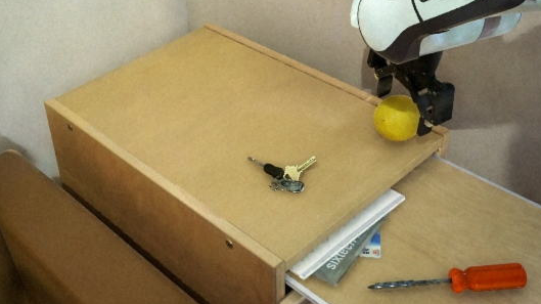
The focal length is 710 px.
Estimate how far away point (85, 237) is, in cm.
100.1
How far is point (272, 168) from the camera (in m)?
1.018
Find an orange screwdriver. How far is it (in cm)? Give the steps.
Location: (488, 275)
Edge pixels: (367, 287), (526, 274)
Size in pixels = √((526 - 367)² + (287 - 274)²) = 160 px
Real size ≈ 19.0 cm
Depth = focal length × real size / size in pixels = 710 × 19.0 / 160 = 84.3 cm
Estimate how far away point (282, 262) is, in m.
0.882
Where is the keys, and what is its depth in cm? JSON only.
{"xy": [295, 186], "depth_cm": 99.7}
